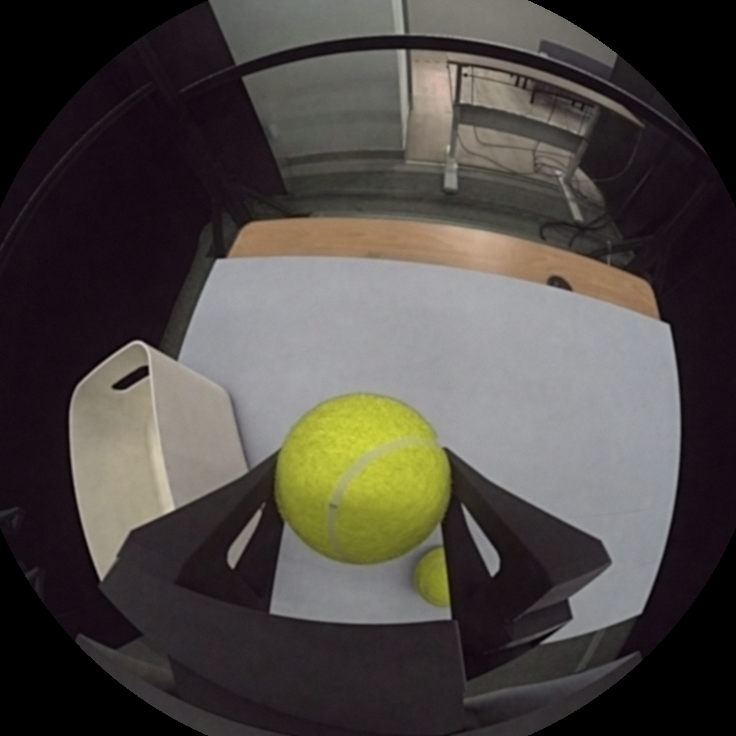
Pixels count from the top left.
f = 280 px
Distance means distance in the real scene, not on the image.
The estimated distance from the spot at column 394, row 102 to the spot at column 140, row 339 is 167.8 cm.
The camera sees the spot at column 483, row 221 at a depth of 110.7 cm.
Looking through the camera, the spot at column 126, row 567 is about 2.9 cm away.
